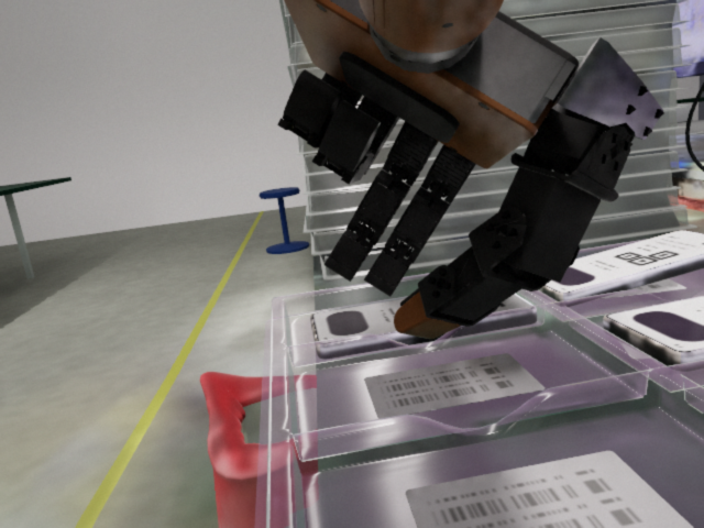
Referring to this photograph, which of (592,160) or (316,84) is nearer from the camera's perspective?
(592,160)

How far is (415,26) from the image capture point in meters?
0.164

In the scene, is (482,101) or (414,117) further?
(414,117)

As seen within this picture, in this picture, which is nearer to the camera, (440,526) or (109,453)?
(440,526)

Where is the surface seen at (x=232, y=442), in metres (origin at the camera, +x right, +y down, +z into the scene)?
(-0.221, 0.330, 1.015)

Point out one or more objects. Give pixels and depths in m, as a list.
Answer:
- white label (458, 391): 0.269 m

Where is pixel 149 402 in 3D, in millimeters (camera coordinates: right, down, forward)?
(-734, 499, 1988)

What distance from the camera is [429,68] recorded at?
0.699 ft

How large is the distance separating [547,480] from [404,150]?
0.236 meters

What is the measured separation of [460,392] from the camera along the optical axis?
268 mm

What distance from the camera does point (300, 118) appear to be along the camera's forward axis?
0.303 metres

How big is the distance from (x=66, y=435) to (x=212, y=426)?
3.281 ft

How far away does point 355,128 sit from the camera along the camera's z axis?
0.945 feet

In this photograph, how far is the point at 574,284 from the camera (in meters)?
0.371

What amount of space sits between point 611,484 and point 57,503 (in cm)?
164.5

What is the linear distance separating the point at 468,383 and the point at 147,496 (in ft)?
4.675

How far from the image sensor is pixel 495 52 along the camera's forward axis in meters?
0.217

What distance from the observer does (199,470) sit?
1534 millimetres
